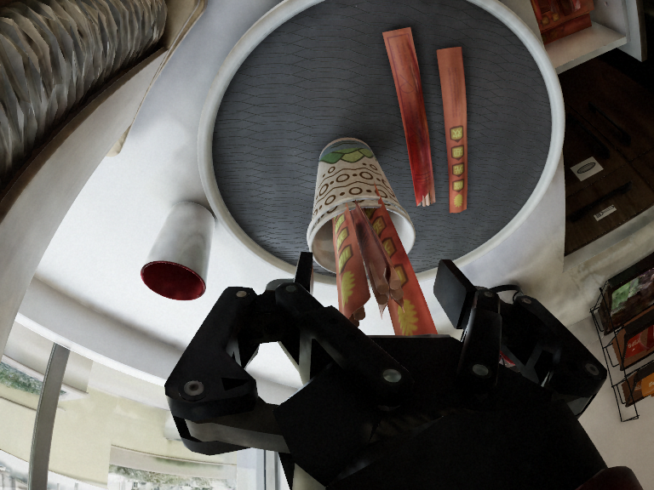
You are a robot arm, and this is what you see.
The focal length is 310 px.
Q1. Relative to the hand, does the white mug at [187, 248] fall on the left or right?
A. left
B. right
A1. A. left

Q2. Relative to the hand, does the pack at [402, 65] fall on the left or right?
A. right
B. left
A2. A. right

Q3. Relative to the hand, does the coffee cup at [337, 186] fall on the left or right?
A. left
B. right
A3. A. left

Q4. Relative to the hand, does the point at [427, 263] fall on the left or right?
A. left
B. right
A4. B. right

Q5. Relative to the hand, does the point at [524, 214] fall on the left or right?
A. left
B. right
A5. B. right

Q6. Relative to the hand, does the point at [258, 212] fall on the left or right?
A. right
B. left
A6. B. left

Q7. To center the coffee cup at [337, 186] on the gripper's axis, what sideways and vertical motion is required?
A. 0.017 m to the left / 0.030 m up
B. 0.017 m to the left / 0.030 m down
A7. A. 0.017 m to the left / 0.030 m up

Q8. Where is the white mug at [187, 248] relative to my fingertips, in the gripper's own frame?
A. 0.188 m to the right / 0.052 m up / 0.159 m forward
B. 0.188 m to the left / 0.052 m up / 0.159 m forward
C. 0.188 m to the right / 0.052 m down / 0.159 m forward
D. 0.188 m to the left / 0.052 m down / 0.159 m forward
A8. D. 0.188 m to the left / 0.052 m down / 0.159 m forward

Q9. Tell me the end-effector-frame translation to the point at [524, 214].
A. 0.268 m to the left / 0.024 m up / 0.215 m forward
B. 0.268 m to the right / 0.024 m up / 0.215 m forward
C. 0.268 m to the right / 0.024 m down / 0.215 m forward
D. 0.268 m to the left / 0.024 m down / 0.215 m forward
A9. C. 0.268 m to the right / 0.024 m down / 0.215 m forward

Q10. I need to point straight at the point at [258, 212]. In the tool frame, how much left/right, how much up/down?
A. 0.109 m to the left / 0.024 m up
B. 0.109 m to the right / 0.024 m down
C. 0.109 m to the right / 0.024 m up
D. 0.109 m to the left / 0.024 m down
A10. D. 0.109 m to the left / 0.024 m down

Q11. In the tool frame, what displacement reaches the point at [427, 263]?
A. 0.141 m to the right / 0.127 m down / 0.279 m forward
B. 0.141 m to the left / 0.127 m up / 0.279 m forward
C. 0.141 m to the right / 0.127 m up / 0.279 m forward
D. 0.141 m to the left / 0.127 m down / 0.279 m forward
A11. A. 0.141 m to the right / 0.127 m down / 0.279 m forward

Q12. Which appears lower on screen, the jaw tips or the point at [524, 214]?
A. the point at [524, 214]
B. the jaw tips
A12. B. the jaw tips

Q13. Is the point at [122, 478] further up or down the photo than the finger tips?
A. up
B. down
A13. B. down

